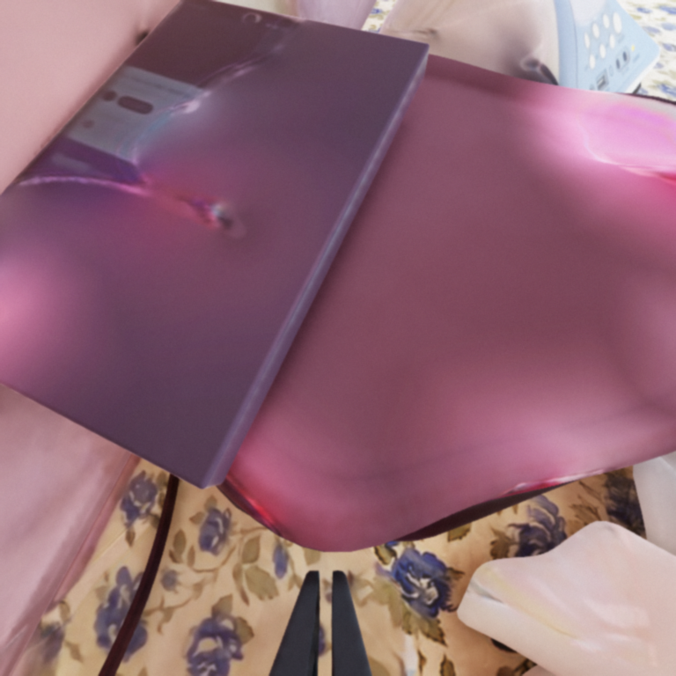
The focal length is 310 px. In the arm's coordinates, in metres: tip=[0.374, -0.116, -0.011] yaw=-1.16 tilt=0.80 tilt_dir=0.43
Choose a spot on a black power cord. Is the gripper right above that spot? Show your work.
Black power cord: at (169, 500)
Spot straight below the gripper: (334, 547)
Offset right in the image ≈ -0.079 m
Offset up in the image ≈ 0.020 m
Image right, in the arm's axes = (cos(yaw), sin(yaw)) = (cos(-1.16), sin(-1.16)) = (0.399, -0.917)
Image up, in the arm's axes = (-sin(yaw), cos(yaw)) = (0.917, 0.399)
Move = offset right × image right + offset up × image up = -0.079 × (0.399, -0.917) + 0.020 × (0.917, 0.399) = (-0.013, 0.080) m
Target = tip + move = (0.374, -0.116) + (-0.013, 0.080) = (0.361, -0.036) m
Length of the move = √((-0.013)² + 0.080²) = 0.081 m
Lined up (within 0.02 m)? 0.081 ≥ 0.02, so no
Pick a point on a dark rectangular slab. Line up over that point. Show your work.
Dark rectangular slab: at (225, 206)
Spot straight below the gripper: (334, 547)
Offset right in the image ≈ -0.031 m
Offset up in the image ≈ 0.105 m
Image right, in the arm's axes = (cos(yaw), sin(yaw)) = (cos(-1.16), sin(-1.16)) = (0.399, -0.917)
Image up, in the arm's axes = (-sin(yaw), cos(yaw)) = (0.917, 0.399)
Move = offset right × image right + offset up × image up = -0.031 × (0.399, -0.917) + 0.105 × (0.917, 0.399) = (0.084, 0.070) m
Target = tip + move = (0.374, -0.116) + (0.084, 0.070) = (0.458, -0.046) m
Length of the move = √(0.084² + 0.070²) = 0.109 m
Lined up before moving (within 0.02 m)? 0.109 ≥ 0.02, so no
